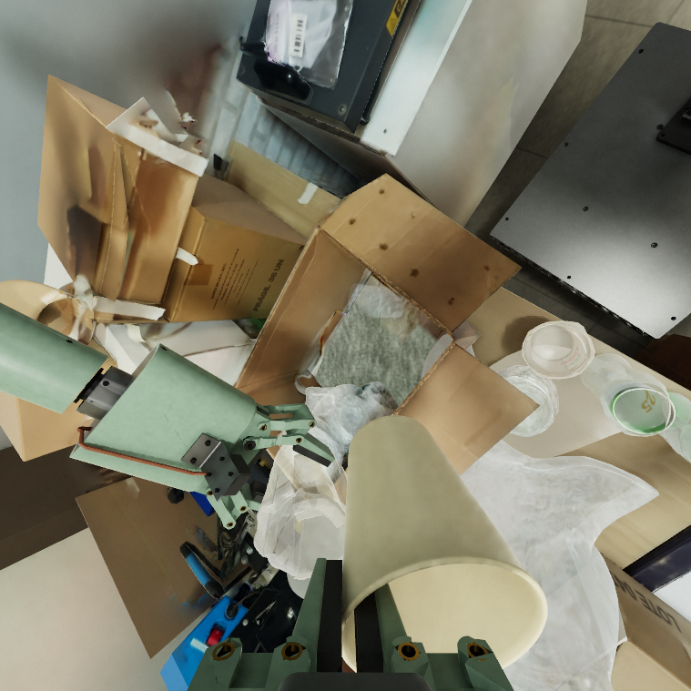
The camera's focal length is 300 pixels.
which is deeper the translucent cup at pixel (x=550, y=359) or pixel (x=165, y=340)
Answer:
pixel (x=165, y=340)
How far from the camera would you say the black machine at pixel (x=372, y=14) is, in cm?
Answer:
approx. 48.0 cm
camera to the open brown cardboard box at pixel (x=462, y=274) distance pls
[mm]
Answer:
approx. 394 mm
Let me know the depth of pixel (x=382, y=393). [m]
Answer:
approx. 0.662 m
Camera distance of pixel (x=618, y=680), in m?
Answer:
approx. 0.379 m
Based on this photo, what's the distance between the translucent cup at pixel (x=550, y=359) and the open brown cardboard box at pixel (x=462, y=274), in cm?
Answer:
approx. 19.5 cm
